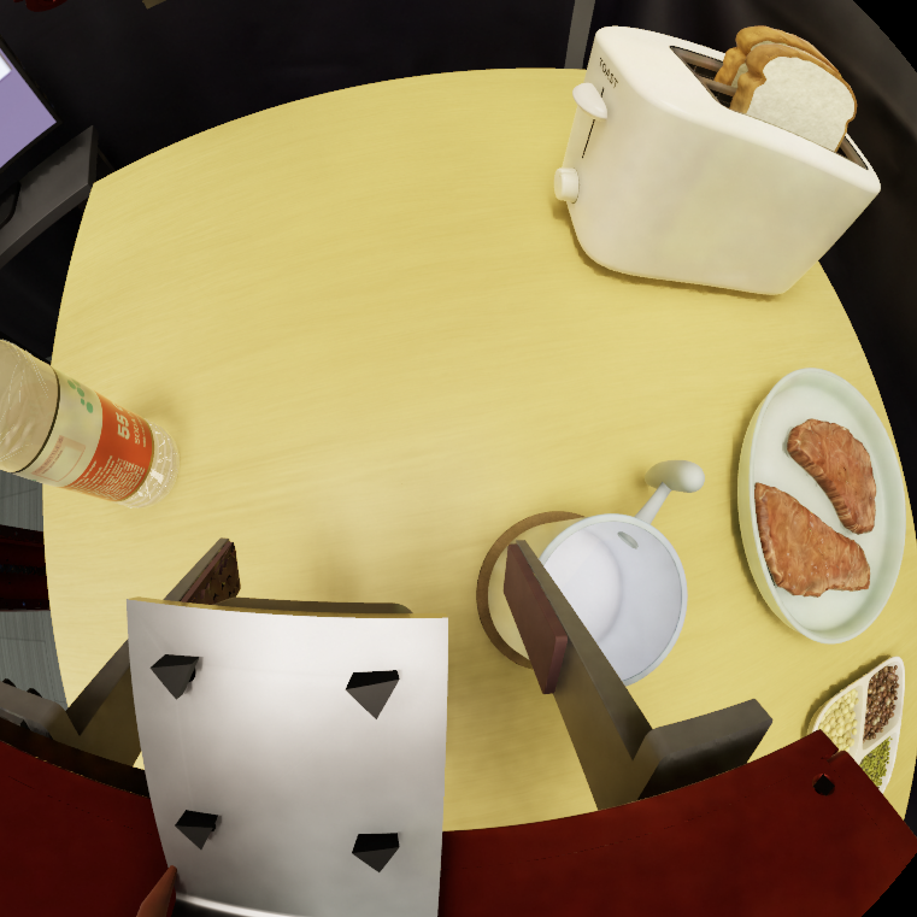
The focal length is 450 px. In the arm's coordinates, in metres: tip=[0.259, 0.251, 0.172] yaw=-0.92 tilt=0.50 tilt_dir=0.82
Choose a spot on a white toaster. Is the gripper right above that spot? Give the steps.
White toaster: pixel (651, 94)
Spot straight below the gripper: (400, 567)
Error right in the picture ≈ 0.145 m
Error up in the picture ≈ 0.224 m
Picture right, in the arm's axes = (cos(yaw), sin(yaw)) = (cos(-0.92), sin(-0.92)) = (0.606, -0.796)
Picture up, in the arm's axes = (-sin(yaw), cos(yaw)) = (0.796, 0.606)
Move = error right × picture right + error up × picture up = 0.145 × (0.606, -0.796) + 0.224 × (0.796, 0.606) = (0.266, 0.020) m
Goal = tip + move = (0.259, 0.251) + (0.266, 0.020) = (0.525, 0.271) m
Length of the move = √(0.266² + 0.020²) = 0.267 m
Lined up (within 0.02 m)? 0.267 ≥ 0.02, so no
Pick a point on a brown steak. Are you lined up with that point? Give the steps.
Brown steak: pixel (795, 545)
Spot straight below the gripper: (400, 567)
Error right in the picture ≈ 0.280 m
Error up in the picture ≈ -0.003 m
Picture right, in the arm's axes = (cos(yaw), sin(yaw)) = (cos(-0.92), sin(-0.92)) = (0.606, -0.796)
Picture up, in the arm's axes = (-sin(yaw), cos(yaw)) = (0.796, 0.606)
Move = error right × picture right + error up × picture up = 0.280 × (0.606, -0.796) + (-0.003) × (0.796, 0.606) = (0.167, -0.225) m
Goal = tip + move = (0.259, 0.251) + (0.167, -0.225) = (0.426, 0.026) m
Length of the move = √(0.167² + (-0.225)²) = 0.280 m
Lined up (within 0.02 m)? 0.280 ≥ 0.02, so no
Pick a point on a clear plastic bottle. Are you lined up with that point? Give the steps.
Clear plastic bottle: pixel (124, 448)
Spot straight below the gripper: (400, 567)
Error right in the picture ≈ -0.158 m
Error up in the picture ≈ 0.061 m
Picture right, in the arm's axes = (cos(yaw), sin(yaw)) = (cos(-0.92), sin(-0.92)) = (0.606, -0.796)
Picture up, in the arm's axes = (-sin(yaw), cos(yaw)) = (0.796, 0.606)
Move = error right × picture right + error up × picture up = -0.158 × (0.606, -0.796) + 0.061 × (0.796, 0.606) = (-0.047, 0.163) m
Goal = tip + move = (0.259, 0.251) + (-0.047, 0.163) = (0.212, 0.414) m
Length of the move = √((-0.047)² + 0.163²) = 0.170 m
Lined up (within 0.02 m)? 0.170 ≥ 0.02, so no
